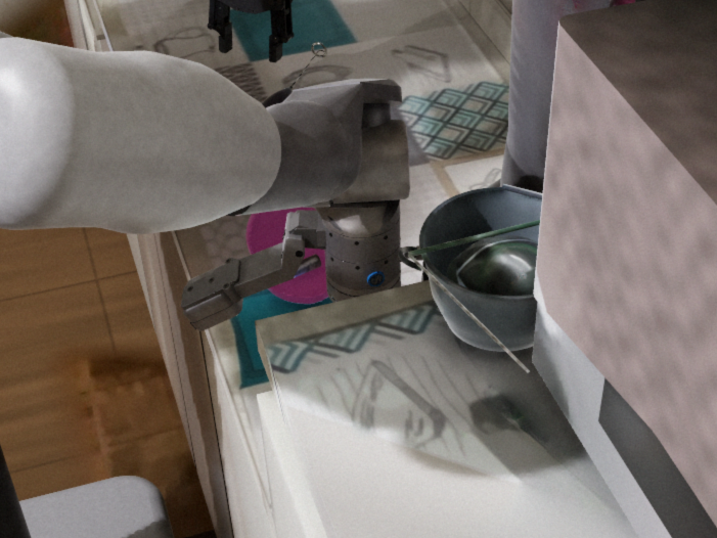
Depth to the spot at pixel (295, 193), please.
Depth: 75.0 cm.

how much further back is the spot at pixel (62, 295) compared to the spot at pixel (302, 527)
165.2 cm.

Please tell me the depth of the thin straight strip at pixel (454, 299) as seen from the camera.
About 75.6 cm.

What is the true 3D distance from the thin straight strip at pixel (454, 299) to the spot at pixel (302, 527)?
My estimate is 17.9 cm.

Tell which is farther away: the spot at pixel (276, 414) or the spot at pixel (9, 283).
The spot at pixel (9, 283), I'd say.

